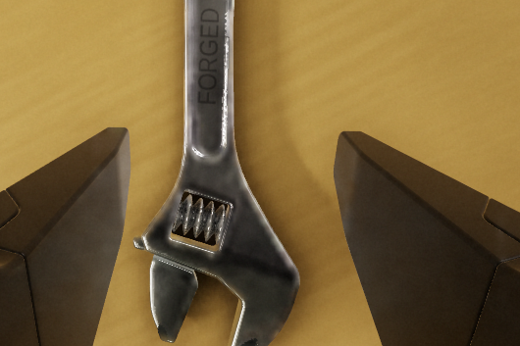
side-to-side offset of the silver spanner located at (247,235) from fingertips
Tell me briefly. Roughly 0.5 cm to the right for the silver spanner.
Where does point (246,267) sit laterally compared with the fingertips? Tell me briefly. 0.5 cm to the right to line up with point (246,267).
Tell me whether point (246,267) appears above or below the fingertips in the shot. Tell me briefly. In the shot, point (246,267) is below the fingertips.
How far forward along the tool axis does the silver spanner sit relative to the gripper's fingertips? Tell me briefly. Estimated 1.5 cm.
